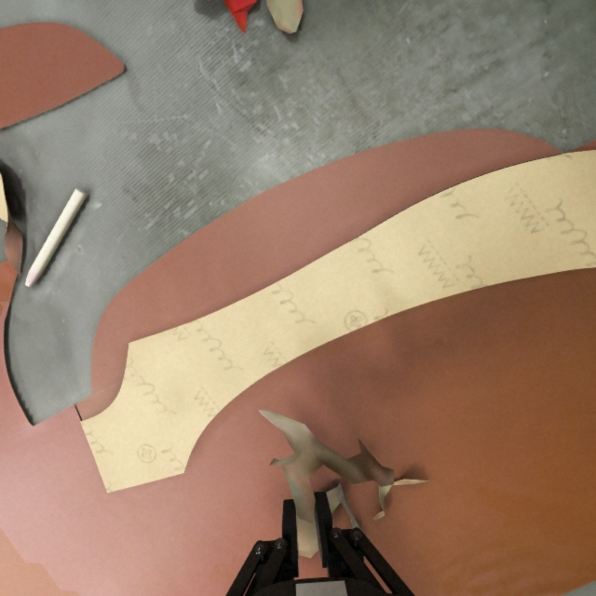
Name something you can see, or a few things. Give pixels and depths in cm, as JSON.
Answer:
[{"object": "jagged branching scrap", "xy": [318, 454], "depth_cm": 15.5}, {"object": "white cylindrical stick", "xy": [60, 227], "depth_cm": 21.3}]

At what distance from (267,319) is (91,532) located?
0.26m

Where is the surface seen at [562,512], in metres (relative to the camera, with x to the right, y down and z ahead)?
(0.203, 0.165, 0.206)

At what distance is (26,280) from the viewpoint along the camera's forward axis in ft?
0.72

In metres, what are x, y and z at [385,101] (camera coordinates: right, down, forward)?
(0.062, -0.140, 0.192)

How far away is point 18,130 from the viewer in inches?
8.54

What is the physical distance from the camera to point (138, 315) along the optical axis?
0.724 feet

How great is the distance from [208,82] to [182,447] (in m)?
0.29

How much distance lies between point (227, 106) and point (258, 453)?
0.27 meters

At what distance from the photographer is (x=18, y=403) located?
0.24 meters

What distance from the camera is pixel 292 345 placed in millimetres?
211

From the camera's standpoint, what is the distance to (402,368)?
0.677 feet

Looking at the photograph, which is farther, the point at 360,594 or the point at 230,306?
the point at 230,306

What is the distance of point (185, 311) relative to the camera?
8.55 inches

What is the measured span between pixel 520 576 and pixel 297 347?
254 millimetres

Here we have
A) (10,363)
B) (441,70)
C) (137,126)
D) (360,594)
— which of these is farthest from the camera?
(10,363)

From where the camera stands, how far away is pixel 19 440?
0.24 metres

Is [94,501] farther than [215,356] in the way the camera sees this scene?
Yes
